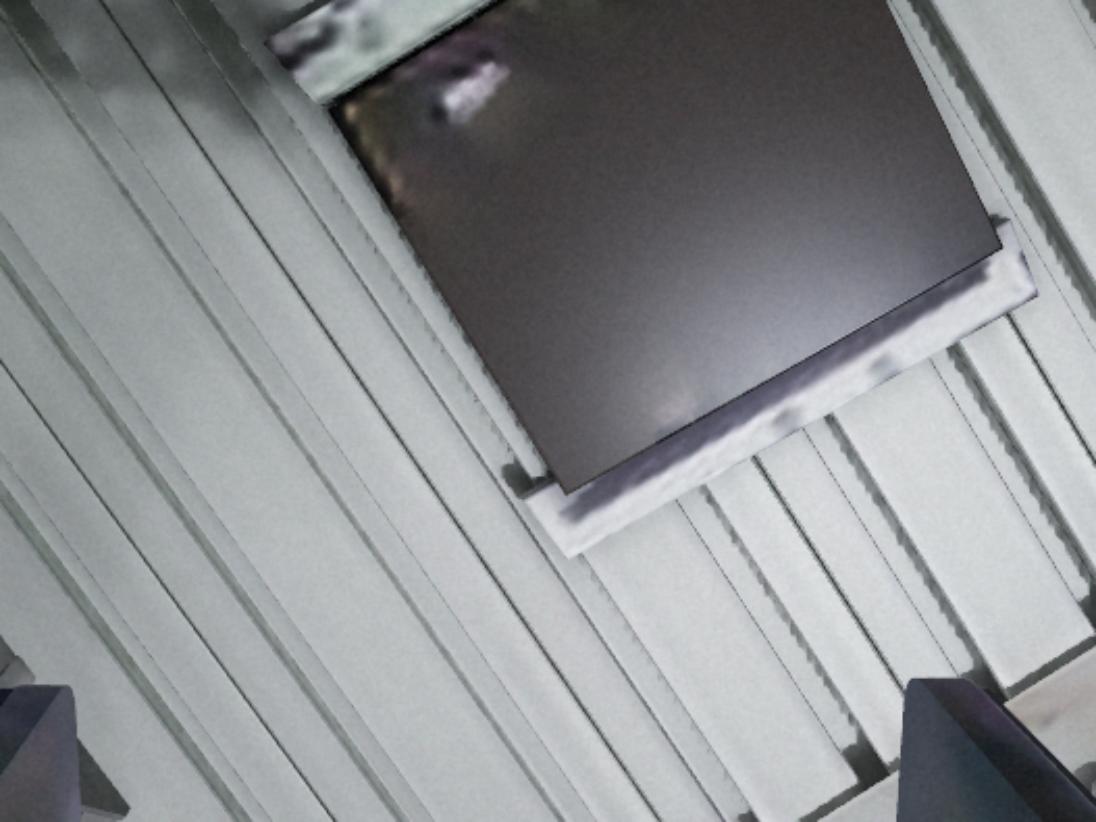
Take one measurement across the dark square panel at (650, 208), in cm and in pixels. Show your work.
Physical size ~ 15.3 cm
Edge pixels: (455, 318), (914, 61)
Apparent size = sqrt((914 - 455)**2 + (318 - 61)**2) = 526 px
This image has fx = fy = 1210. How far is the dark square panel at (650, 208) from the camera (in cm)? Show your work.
Depth = focal length * physical size / apparent size = 1210 * 15.3 / 526 = 35.2 cm
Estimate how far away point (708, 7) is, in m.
0.347
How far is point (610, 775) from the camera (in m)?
0.397
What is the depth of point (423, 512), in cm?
38.3
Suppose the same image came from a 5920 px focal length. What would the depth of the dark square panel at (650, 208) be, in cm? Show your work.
Depth = focal length * physical size / apparent size = 5920 * 15.3 / 526 = 172.2 cm
